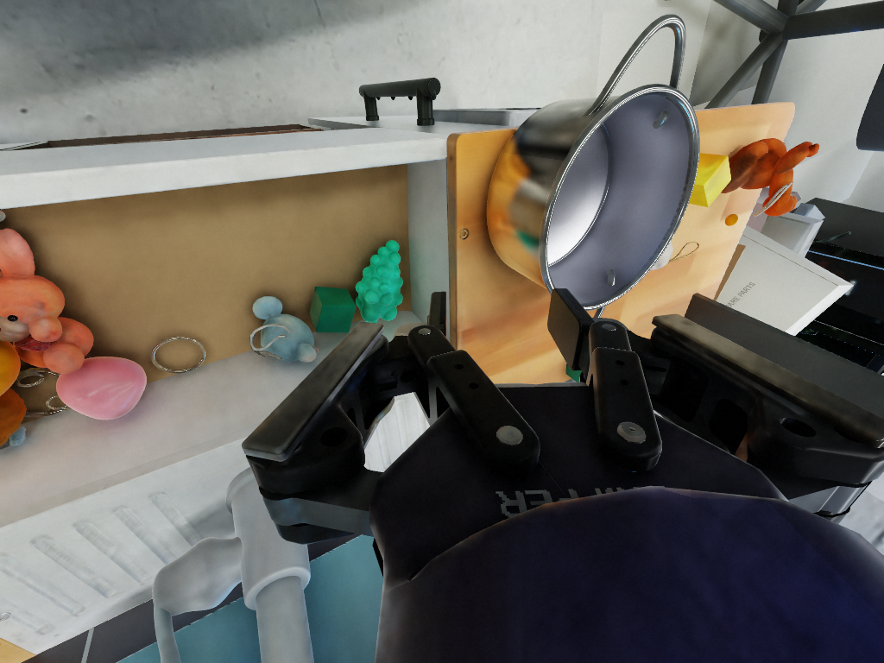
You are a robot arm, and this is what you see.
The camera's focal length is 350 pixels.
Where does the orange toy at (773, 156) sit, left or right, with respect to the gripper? right
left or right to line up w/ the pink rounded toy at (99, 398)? left
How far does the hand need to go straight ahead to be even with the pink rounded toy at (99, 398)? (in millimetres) 25 mm
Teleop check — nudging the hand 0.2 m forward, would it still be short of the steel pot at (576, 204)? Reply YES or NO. NO
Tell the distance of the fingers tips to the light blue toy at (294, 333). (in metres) 0.187 m
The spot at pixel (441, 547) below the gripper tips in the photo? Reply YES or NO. YES
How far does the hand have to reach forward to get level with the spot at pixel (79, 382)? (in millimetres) 27 mm
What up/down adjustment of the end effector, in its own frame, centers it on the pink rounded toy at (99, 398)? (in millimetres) down by 75 mm
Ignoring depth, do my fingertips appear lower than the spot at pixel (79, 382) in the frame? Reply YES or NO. NO
